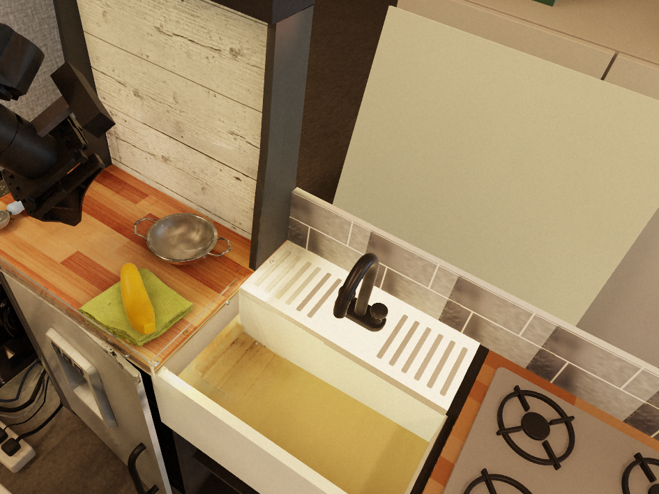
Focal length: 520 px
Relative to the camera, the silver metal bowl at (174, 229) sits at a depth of 76.1 cm.
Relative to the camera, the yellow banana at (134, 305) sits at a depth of 62.7 cm.
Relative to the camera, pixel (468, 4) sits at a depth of 104.7 cm.
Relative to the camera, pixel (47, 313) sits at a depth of 72.4 cm.
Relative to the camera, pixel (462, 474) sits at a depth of 56.6 cm.
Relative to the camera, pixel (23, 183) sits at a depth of 57.7 cm.
